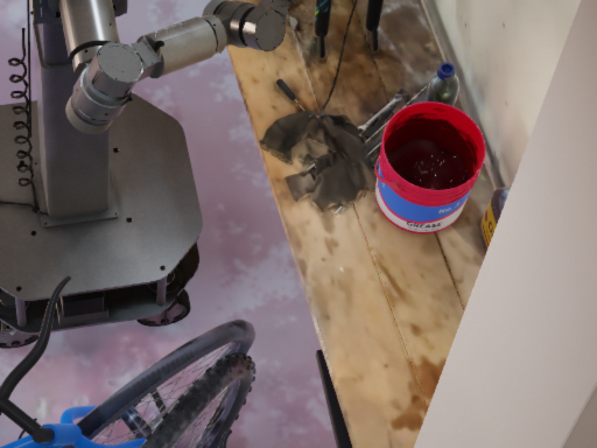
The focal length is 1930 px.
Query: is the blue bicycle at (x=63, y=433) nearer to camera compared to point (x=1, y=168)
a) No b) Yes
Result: b
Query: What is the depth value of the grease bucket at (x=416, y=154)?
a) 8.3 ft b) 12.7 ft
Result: b
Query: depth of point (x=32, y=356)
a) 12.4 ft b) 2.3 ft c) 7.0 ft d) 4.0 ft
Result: a
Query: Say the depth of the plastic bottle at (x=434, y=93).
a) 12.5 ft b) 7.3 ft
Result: a
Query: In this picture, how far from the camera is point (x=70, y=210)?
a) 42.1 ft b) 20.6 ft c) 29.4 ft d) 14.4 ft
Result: d
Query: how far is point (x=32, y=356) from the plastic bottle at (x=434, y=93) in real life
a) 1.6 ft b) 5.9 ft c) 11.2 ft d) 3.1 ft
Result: d
